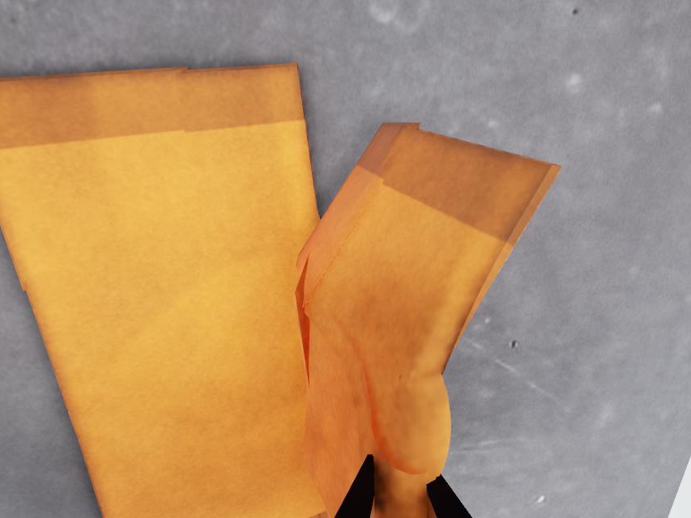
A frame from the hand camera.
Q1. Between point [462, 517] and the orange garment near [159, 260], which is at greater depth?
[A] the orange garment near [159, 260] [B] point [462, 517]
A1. A

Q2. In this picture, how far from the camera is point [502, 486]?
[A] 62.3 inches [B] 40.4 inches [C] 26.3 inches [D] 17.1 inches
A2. D

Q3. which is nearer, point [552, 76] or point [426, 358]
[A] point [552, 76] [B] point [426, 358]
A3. B

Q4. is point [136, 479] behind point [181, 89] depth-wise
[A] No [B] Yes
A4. B

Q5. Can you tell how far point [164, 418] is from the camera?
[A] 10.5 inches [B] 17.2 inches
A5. A

